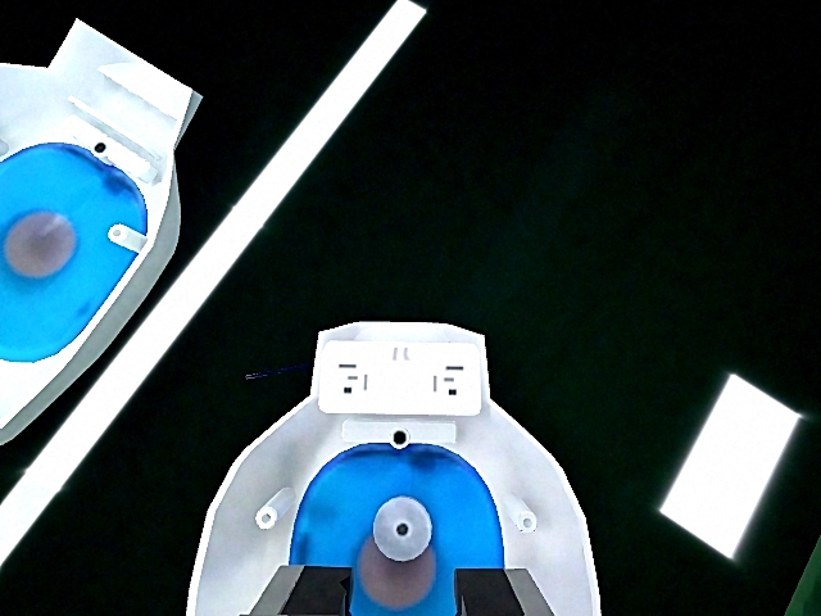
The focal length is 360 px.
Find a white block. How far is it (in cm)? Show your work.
Pixel: (420, 376)
Edge pixels: (320, 376), (480, 379)
Apparent size = sqrt((480 - 320)^2 + (379 - 376)^2) = 160 px
True size ≈ 4.1 cm
Distance = focal length * true size / apparent size = 360 * 4.1 / 160 = 9.2 cm
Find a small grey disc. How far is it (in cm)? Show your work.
Pixel: (393, 524)
Edge pixels: (373, 528), (430, 528)
Apparent size = 430 - 373 = 57 px
True size ≈ 1.5 cm
Distance = focal length * true size / apparent size = 360 * 1.5 / 57 = 9.5 cm
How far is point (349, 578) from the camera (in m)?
0.069
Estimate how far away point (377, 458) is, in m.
0.104
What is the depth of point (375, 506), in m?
0.102
